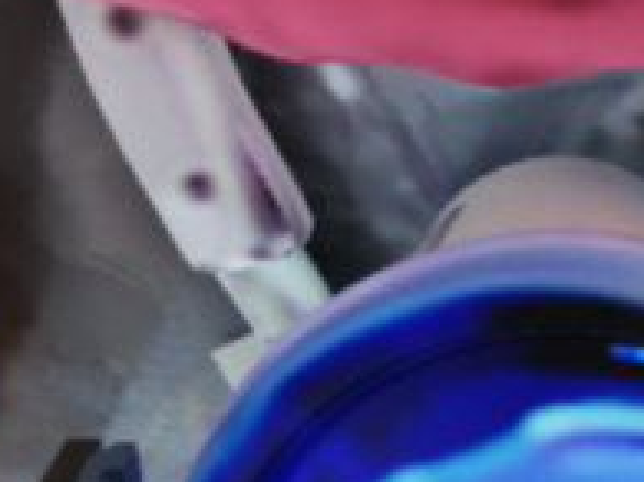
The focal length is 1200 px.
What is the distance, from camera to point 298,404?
0.368ft

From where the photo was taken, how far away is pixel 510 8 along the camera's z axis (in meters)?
0.16

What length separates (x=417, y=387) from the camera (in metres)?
0.11

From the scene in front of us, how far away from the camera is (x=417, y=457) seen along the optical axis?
0.12 m
